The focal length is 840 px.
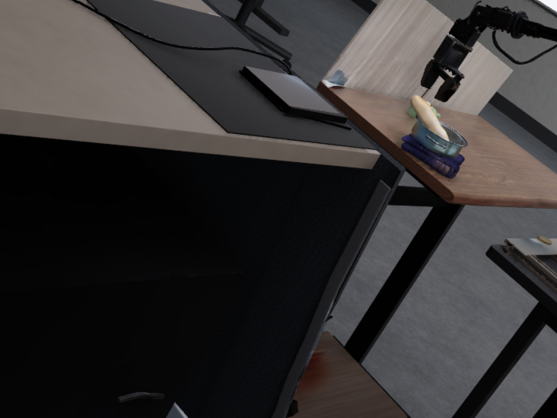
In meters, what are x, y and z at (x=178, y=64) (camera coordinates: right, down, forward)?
(-0.135, -0.196, 1.156)

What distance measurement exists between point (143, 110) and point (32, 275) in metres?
0.265

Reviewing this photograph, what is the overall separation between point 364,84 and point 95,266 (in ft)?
2.247

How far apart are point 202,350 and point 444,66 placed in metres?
0.697

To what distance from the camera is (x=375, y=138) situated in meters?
1.426

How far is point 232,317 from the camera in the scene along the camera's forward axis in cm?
155.8

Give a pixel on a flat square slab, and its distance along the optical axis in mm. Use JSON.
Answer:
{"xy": [305, 100], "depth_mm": 1243}

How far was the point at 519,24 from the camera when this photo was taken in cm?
148.6

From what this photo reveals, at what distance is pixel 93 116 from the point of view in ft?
2.910

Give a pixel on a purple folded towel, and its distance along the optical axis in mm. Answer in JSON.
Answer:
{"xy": [445, 165], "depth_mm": 1369}

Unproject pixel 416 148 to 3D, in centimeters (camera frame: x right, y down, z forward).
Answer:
(22.9, -10.0, 138.8)

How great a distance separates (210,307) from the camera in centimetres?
132.5

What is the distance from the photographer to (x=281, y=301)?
4.774ft

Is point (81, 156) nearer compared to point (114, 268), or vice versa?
point (114, 268)

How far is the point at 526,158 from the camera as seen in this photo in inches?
71.23

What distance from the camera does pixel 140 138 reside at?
3.079ft

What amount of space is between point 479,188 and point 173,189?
59.2 cm

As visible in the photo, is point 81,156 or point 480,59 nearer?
point 81,156

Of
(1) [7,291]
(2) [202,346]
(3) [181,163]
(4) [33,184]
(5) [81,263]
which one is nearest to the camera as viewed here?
(1) [7,291]
